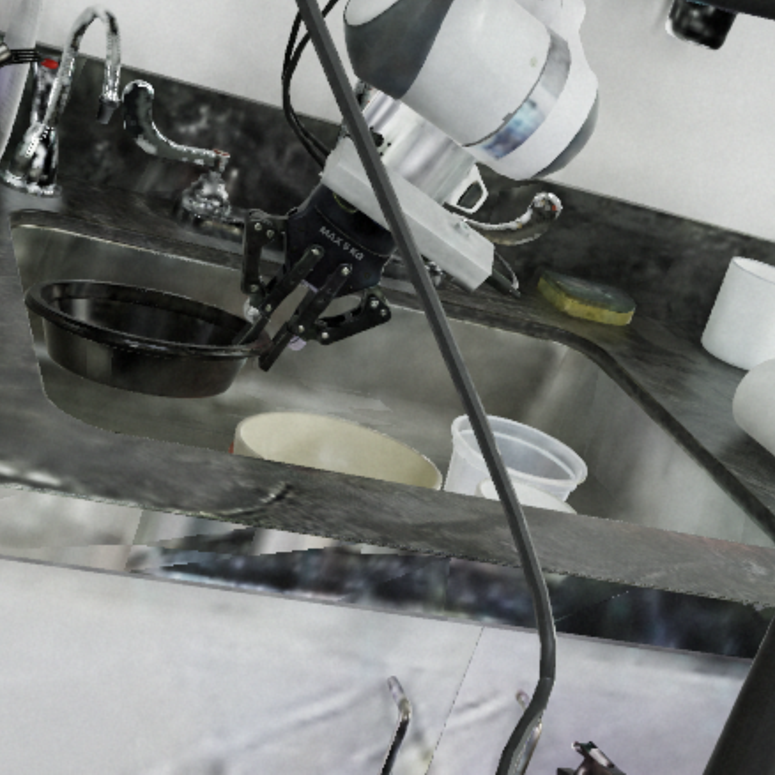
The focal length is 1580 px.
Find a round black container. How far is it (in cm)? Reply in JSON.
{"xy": [190, 333], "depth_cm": 124.3}
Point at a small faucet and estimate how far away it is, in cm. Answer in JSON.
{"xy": [36, 151], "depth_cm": 125.7}
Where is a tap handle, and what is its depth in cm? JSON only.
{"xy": [142, 124], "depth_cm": 126.4}
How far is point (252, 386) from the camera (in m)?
1.349
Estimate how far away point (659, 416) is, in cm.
129.5
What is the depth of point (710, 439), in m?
1.254
